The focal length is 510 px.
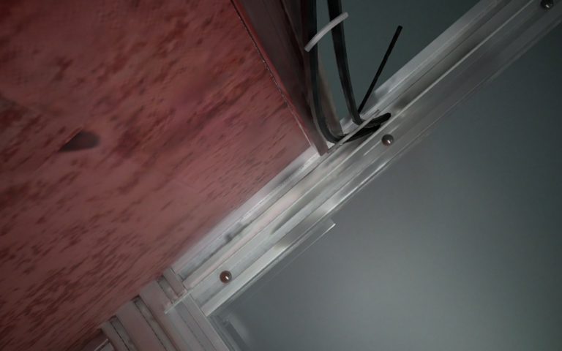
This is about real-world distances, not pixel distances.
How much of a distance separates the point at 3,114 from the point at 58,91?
2.2 centimetres

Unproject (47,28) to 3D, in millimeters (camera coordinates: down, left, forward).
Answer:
(-52, 82, 181)

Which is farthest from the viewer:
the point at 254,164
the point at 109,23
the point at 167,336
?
the point at 167,336

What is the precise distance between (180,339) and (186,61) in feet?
0.98

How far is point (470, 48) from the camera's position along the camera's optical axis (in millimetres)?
468

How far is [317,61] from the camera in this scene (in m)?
0.28

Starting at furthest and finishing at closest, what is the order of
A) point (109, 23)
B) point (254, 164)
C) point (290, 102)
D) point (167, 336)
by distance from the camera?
point (167, 336) > point (254, 164) > point (290, 102) > point (109, 23)

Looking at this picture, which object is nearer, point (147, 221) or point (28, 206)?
point (28, 206)

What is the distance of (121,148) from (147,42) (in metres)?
0.07

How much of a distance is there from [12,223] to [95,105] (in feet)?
0.26

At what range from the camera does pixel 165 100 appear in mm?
264

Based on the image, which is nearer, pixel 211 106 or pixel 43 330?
pixel 211 106

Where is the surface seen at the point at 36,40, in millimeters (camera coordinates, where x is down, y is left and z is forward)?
(-48, 86, 182)

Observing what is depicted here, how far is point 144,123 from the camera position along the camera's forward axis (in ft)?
0.88

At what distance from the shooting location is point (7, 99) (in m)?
0.19

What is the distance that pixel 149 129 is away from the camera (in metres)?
0.27

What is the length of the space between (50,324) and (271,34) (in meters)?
0.28

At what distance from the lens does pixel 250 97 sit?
0.32m

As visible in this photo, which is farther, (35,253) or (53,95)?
(35,253)

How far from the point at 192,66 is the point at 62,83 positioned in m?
0.07

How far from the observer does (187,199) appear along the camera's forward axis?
38.3cm

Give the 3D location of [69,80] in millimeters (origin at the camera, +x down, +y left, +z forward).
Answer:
(-38, 85, 207)

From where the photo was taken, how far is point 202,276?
474 mm
